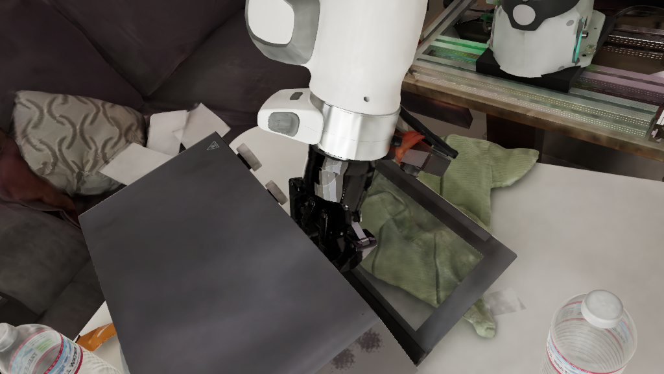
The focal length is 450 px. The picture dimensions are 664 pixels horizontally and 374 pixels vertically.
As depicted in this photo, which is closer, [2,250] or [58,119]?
[2,250]

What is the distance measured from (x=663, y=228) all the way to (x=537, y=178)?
0.549 ft

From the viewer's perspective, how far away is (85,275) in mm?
1223

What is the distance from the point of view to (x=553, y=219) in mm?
629

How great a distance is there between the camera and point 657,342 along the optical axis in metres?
0.50

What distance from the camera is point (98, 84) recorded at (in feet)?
5.39

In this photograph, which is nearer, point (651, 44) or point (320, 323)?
point (320, 323)

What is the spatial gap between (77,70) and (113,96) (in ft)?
0.46

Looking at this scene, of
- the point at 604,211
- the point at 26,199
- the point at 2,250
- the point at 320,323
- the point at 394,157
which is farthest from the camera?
the point at 26,199

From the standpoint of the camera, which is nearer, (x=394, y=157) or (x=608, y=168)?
(x=394, y=157)

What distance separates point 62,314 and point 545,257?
1.14 metres

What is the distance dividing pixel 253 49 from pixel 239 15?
0.37 metres

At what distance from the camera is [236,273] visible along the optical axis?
1.456 ft

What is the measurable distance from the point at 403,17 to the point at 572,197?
0.43 meters

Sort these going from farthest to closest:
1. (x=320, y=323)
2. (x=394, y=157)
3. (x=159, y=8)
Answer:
(x=159, y=8)
(x=394, y=157)
(x=320, y=323)

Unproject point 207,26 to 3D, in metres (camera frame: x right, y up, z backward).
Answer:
(-0.542, 0.694, -1.970)

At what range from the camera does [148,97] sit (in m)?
1.80

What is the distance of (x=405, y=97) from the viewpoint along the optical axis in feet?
3.26

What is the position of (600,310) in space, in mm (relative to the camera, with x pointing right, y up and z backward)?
(206, -94, -347)

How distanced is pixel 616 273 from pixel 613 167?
0.83 metres

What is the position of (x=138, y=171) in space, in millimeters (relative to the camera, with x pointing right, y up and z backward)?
(-611, 48, -1432)

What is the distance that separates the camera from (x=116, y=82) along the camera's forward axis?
5.559 feet

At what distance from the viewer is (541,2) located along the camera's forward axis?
2.268ft
